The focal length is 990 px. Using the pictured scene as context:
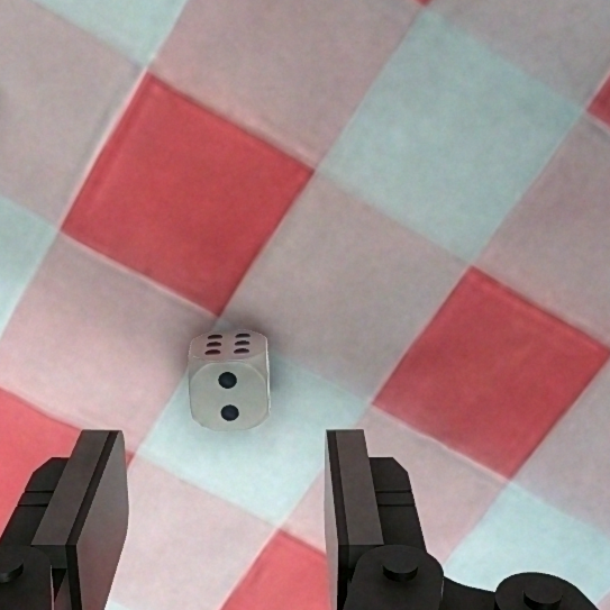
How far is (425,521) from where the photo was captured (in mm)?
243

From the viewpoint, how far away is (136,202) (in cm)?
21.0

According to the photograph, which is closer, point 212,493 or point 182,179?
point 182,179

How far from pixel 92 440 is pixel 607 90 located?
126mm

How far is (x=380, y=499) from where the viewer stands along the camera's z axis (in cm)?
16.1

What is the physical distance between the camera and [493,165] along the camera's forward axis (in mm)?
211

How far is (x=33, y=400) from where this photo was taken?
0.23 m

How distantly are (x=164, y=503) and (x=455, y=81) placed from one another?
4.76 inches

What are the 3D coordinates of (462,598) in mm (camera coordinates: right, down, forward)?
(22, 41, 138)

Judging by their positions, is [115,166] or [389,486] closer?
[389,486]

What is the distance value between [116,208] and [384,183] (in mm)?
58

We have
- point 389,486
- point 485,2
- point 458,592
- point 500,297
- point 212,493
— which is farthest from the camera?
point 212,493

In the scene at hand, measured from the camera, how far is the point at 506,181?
0.21 metres

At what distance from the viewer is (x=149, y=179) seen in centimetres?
20.8

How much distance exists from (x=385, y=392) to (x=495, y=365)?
2.6 centimetres

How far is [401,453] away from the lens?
23.6 cm

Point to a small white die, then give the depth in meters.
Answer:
(212, 390), 0.210 meters

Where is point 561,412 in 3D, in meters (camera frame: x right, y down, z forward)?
(0.060, 0.025, 0.233)
